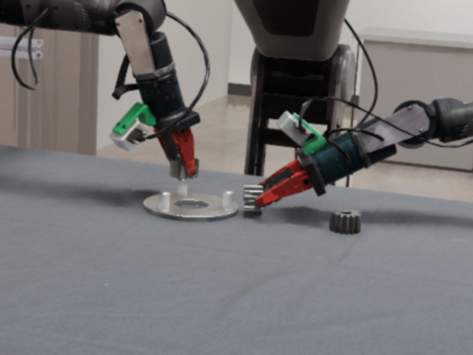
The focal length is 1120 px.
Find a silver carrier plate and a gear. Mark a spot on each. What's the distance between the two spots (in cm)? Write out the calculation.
Silver carrier plate: at (168, 210), depth ≈ 156.4 cm
Gear: at (181, 173), depth ≈ 162.9 cm
Offset across the image ≈ 5.6 cm
Depth offset = 162.9 - 156.4 = 6.5 cm
Total distance = √(offset across the image² + depth offset²) = √(5.6² + 6.5²) = 8.6 cm
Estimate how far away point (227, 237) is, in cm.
147.6
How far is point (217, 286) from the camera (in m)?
1.274
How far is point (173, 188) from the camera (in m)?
1.727
